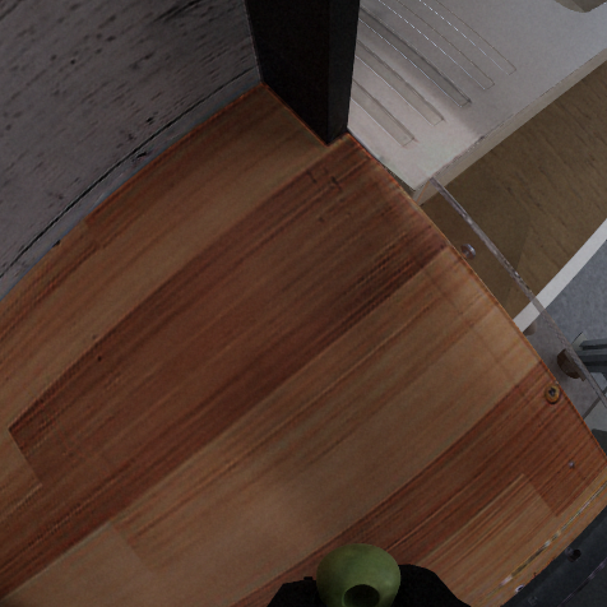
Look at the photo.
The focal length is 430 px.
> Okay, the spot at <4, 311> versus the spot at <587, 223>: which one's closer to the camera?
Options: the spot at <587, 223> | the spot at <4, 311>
the spot at <4, 311>
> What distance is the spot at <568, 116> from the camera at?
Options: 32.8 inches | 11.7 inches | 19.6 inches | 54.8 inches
11.7 inches
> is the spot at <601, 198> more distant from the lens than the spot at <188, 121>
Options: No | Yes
Yes
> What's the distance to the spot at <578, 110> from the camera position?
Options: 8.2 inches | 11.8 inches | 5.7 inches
11.8 inches
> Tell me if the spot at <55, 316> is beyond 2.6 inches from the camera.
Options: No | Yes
Yes
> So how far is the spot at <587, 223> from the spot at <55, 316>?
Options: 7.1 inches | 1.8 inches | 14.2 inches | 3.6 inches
14.2 inches
